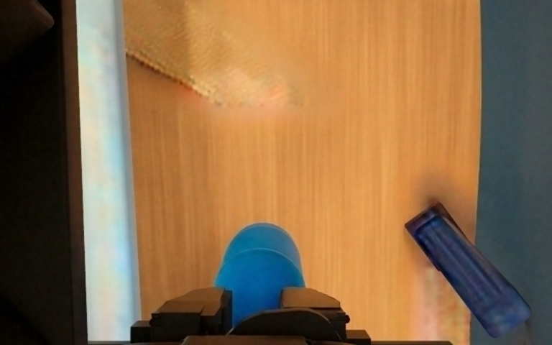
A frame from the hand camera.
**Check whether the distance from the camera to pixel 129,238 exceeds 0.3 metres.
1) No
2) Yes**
1

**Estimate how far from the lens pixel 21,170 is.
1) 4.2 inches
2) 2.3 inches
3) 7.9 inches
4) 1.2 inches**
4

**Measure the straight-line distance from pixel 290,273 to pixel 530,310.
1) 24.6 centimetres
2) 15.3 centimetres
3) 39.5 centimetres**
2

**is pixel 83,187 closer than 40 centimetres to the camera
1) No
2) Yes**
2

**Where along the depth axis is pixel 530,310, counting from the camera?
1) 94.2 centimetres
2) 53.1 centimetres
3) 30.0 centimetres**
3

